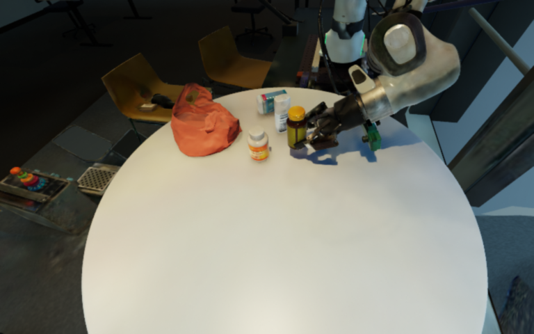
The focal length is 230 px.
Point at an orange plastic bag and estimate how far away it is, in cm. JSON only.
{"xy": [202, 138], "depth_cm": 64.3}
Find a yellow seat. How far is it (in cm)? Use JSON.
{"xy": [237, 67], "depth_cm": 170.5}
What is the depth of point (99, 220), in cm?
56.2
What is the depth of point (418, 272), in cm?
44.2
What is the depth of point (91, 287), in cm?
46.8
